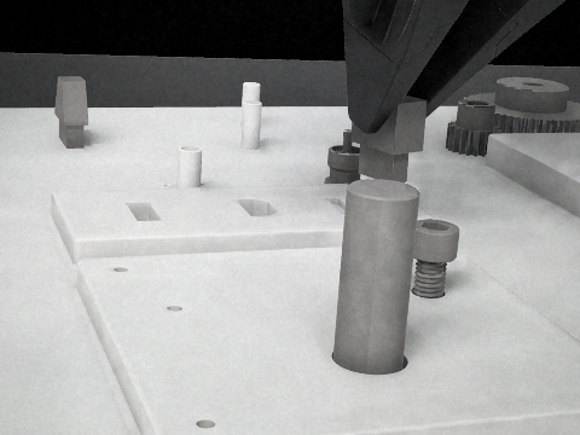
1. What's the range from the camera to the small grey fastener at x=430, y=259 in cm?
30.9
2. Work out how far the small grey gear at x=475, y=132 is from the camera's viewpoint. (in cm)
50.2
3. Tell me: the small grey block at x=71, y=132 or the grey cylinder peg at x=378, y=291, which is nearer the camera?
grey cylinder peg
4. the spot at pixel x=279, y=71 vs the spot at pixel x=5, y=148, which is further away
spot at pixel x=279, y=71
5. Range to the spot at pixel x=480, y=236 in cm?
39.8
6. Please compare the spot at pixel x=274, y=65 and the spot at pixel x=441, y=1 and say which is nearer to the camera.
spot at pixel x=441, y=1
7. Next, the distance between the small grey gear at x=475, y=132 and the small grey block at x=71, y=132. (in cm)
16.6
